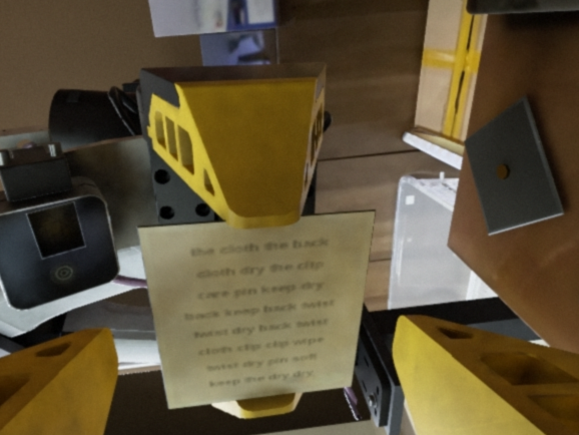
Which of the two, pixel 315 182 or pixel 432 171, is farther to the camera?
pixel 432 171

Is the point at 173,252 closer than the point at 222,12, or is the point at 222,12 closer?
the point at 173,252

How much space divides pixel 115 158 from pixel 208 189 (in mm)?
94

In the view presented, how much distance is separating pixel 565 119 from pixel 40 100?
63.61 inches

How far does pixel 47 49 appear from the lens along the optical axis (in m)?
1.253

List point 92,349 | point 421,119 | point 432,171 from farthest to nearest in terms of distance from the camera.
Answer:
point 432,171 → point 421,119 → point 92,349

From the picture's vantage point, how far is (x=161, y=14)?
829mm

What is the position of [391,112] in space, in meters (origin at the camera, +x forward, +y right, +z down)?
(1.092, 0.286, -0.301)

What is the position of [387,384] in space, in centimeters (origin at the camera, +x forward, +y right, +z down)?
(39.6, 9.7, 16.8)

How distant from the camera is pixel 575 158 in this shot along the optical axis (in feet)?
0.544

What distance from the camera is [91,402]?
0.251ft

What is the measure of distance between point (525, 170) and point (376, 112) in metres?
0.947

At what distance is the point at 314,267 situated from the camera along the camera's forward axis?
90mm

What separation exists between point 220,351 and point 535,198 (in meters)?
0.165

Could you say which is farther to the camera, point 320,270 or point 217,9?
point 217,9

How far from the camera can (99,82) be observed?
1332 millimetres

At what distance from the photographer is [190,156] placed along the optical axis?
97 mm

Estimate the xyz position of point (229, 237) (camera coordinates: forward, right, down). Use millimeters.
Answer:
(82, -13, 4)

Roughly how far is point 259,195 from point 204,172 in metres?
0.016

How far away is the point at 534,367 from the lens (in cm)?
7.3

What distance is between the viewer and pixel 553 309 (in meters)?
0.188

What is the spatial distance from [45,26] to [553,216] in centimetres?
157.3

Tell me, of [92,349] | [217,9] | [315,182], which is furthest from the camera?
[217,9]
